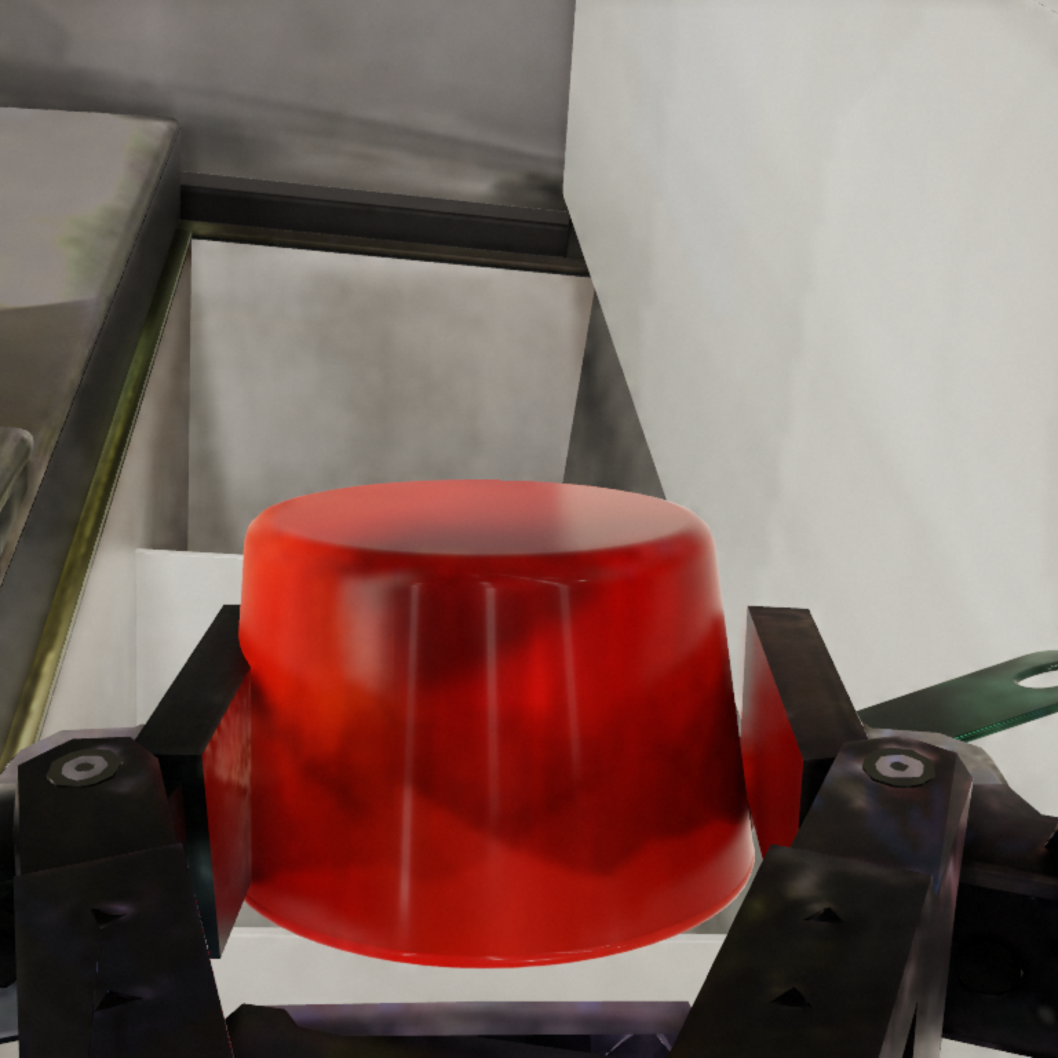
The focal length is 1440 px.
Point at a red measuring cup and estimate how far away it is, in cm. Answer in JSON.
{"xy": [546, 670], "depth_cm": 13.4}
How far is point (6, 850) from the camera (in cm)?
11.7
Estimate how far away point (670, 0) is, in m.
0.798
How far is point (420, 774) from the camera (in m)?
0.134
